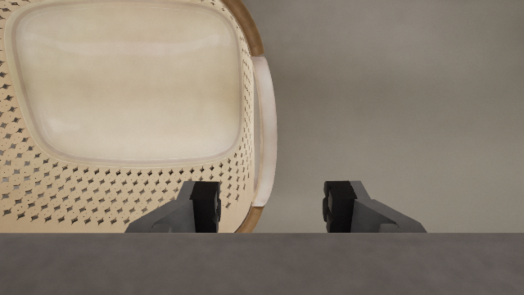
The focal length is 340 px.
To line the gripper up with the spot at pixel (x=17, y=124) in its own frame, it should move 27.1 centimeters to the left and 4.7 centimeters down.
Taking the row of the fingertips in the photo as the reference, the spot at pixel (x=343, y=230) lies below it.
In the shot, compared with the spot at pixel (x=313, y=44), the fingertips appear lower.
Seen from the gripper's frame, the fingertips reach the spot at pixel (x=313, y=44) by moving 5.0 centimeters to the right, 3.4 centimeters up and 25.0 centimeters forward.
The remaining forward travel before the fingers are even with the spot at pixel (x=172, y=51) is 24.0 centimeters.
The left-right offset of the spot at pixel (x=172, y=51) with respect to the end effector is 9.8 centimeters to the left.
